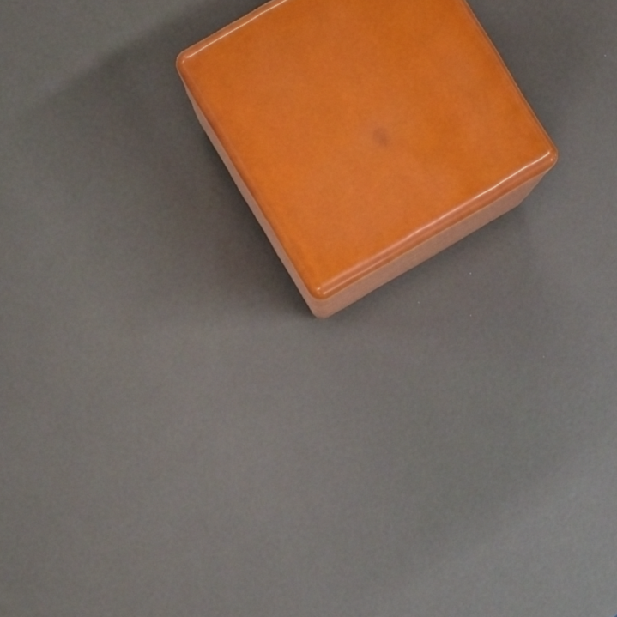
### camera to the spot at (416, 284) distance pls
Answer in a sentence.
The distance between the lens and the spot at (416, 284) is 11.4 inches.

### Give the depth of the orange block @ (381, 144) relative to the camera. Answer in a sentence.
In this image, the depth of the orange block @ (381, 144) is roughly 9.4 inches.

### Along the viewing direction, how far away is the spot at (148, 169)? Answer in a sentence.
The camera sees the spot at (148, 169) at a depth of 11.5 inches.

